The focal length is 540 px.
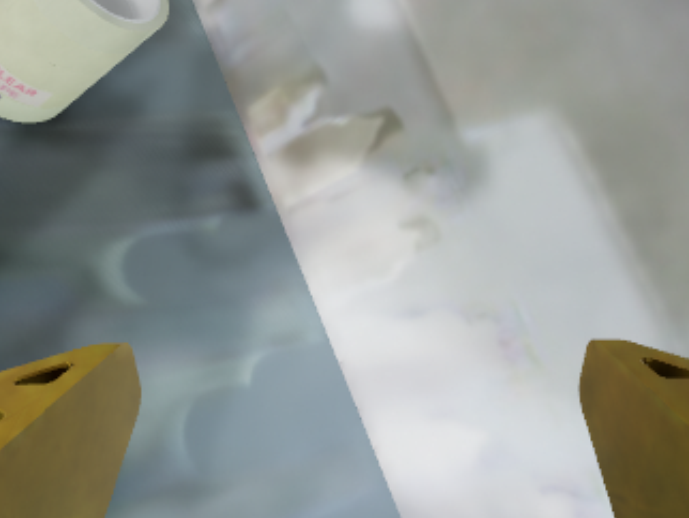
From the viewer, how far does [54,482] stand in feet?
0.265

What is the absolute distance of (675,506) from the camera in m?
0.073

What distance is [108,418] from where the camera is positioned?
0.093 meters

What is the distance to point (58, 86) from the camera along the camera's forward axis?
0.697 feet

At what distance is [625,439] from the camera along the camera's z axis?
8.4cm

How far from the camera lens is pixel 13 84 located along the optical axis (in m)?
0.209

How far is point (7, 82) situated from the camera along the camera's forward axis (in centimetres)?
20.8

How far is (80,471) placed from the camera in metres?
0.087

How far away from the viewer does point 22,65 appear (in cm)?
20.0
